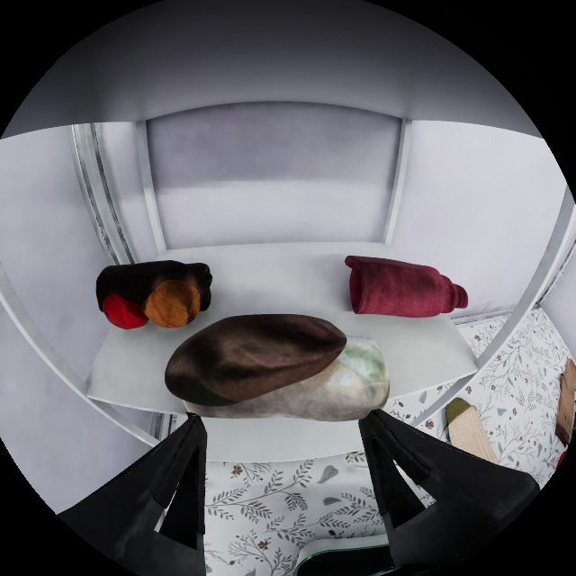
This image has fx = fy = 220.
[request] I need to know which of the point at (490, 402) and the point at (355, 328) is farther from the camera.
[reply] The point at (490, 402)
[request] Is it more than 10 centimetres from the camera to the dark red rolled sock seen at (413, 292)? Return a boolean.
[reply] True
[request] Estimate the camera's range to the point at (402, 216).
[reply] 26.2 centimetres
